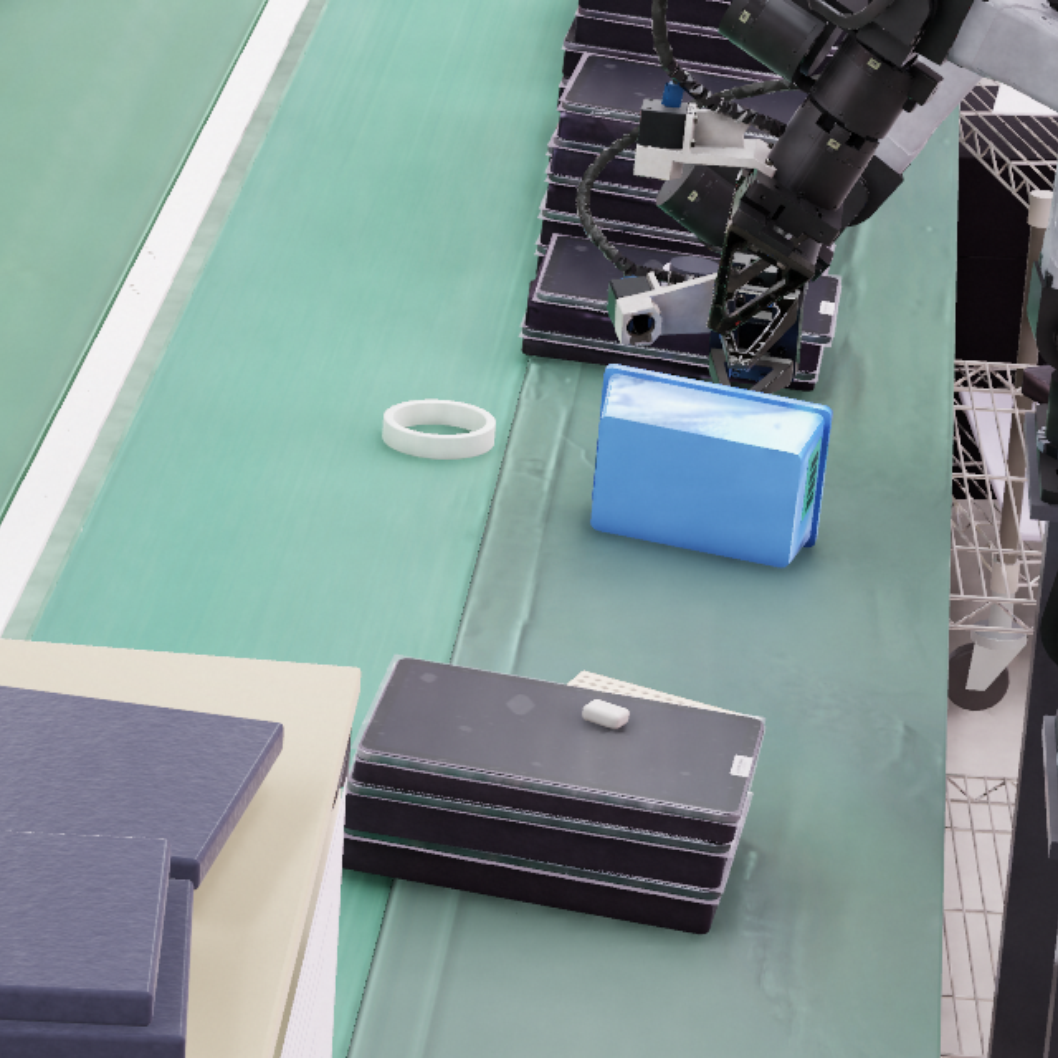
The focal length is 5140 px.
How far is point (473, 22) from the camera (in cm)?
508.0
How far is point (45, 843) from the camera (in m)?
2.153
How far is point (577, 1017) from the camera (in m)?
3.044
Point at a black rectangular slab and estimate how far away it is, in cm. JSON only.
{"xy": [676, 741], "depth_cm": 322.6}
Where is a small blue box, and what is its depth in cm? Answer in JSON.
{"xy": [716, 495], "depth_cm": 374.8}
